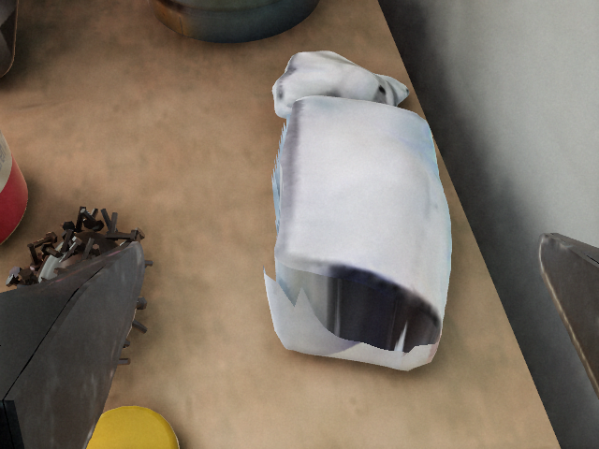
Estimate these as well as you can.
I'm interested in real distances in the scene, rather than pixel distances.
The vector from point (583, 118) to point (147, 294) has a length of six inches.
From the lens, point (147, 294) is about ten inches away.
From where the picture was taken, point (517, 67) is about eleven inches away.
In camera coordinates, point (583, 118) has a depth of nine inches.
In camera coordinates, point (543, 394) has a depth of twelve inches.
